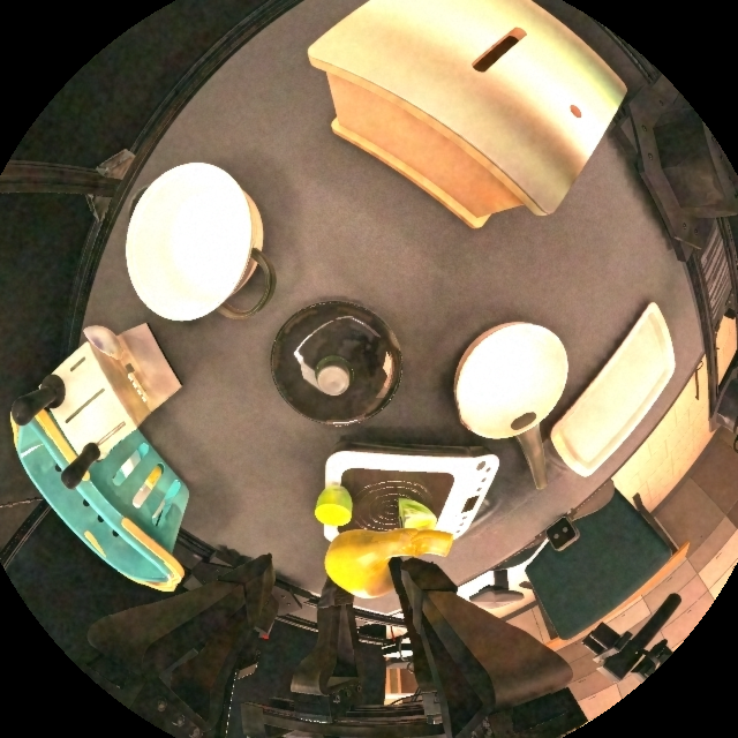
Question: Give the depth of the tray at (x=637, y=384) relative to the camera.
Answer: Depth: 262 mm.

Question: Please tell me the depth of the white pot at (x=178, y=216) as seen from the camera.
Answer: 189 mm, roughly.

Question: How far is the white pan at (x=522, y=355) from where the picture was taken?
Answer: Its depth is about 246 mm.

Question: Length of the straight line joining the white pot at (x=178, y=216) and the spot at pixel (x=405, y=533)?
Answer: Just about 282 mm.

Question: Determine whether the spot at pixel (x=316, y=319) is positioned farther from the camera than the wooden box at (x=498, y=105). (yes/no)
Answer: Yes.

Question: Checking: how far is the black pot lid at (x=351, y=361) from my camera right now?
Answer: Estimated at 230 mm.

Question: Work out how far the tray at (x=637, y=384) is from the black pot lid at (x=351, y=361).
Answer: roughly 372 mm

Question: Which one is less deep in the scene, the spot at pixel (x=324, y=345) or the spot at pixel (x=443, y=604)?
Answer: The spot at pixel (x=443, y=604).

